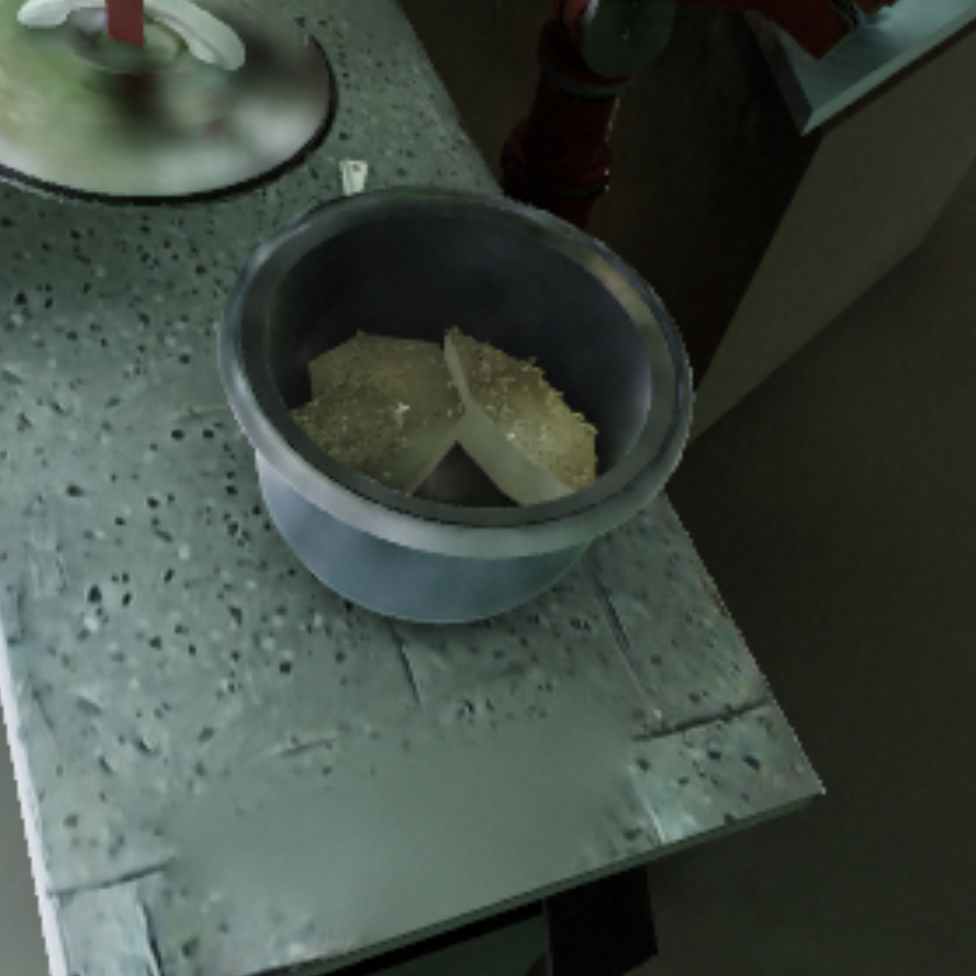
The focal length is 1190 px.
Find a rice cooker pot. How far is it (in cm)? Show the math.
Position in the image: (460, 271)
Opposite edges: (276, 526), (601, 244)
Size in the image = √((601 - 276)² + (526 - 244)²) = 430 px
Actual size ≈ 30.5 cm
Depth = focal length · actual size / size in the image = 1190 · 30.5 / 430 = 84.4 cm
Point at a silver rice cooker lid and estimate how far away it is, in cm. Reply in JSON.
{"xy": [211, 127], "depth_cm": 78.8}
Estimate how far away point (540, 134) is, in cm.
147.3
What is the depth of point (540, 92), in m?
1.443
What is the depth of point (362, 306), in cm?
89.1
